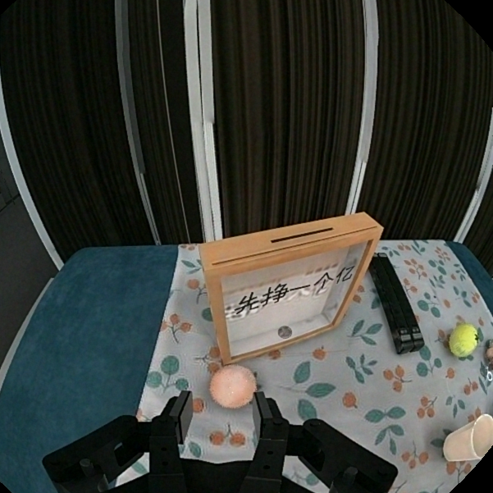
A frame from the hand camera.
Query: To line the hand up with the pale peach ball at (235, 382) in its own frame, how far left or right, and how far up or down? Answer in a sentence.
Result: The in-plane displacement from the gripper axis to the pale peach ball at (235, 382) amounts to 1.2cm to the right and 4.8cm down.
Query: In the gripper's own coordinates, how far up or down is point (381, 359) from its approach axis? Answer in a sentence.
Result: The up/down offset of point (381, 359) from the tool axis, in the gripper's own frame, is 6.3cm down.
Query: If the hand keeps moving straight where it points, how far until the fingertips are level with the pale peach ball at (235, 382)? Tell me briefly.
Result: Approx. 14.3cm.
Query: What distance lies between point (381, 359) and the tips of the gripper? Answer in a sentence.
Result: The gap is 34.0cm.
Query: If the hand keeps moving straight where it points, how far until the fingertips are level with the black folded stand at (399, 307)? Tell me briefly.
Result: Around 22.8cm to go.
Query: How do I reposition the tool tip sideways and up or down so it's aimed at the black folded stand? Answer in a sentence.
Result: The offset is 34.4cm to the right and 2.3cm up.
